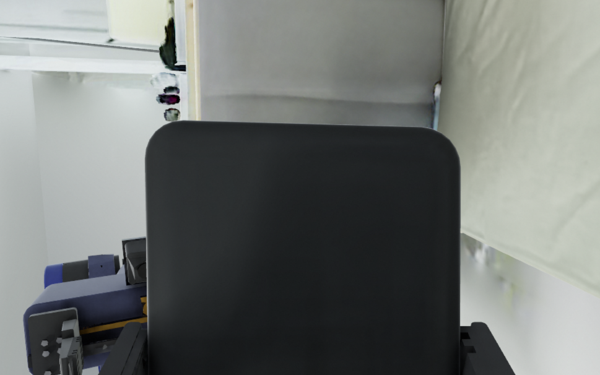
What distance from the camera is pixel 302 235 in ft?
0.334

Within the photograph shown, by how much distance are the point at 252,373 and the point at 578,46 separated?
1.553ft

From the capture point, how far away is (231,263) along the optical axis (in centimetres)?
10.2

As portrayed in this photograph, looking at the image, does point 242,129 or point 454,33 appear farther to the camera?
point 454,33

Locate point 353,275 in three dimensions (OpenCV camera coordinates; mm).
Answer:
(12, 19, 102)

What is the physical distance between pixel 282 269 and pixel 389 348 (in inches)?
1.16

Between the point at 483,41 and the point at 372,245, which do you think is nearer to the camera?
the point at 372,245

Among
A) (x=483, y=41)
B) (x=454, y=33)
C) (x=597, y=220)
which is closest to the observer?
(x=597, y=220)

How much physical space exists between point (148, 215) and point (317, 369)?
2.00 inches

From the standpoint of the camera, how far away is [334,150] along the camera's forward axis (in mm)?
101

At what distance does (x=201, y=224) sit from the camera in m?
0.102

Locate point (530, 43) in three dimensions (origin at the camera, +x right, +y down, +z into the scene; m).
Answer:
(0.250, -0.157, 0.505)

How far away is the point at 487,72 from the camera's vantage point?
0.577 m

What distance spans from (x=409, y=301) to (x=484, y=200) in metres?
0.531

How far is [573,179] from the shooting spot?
0.456 m

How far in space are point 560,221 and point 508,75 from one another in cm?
18.0

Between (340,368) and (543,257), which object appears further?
(543,257)

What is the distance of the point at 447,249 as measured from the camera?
10.2cm

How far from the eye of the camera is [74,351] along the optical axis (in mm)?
237

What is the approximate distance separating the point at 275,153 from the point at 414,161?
0.099ft

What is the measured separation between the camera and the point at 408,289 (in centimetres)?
10.2

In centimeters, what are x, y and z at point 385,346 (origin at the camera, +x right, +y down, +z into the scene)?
(1.9, 3.5, 10.3)

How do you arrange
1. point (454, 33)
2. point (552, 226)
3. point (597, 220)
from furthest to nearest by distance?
point (454, 33)
point (552, 226)
point (597, 220)
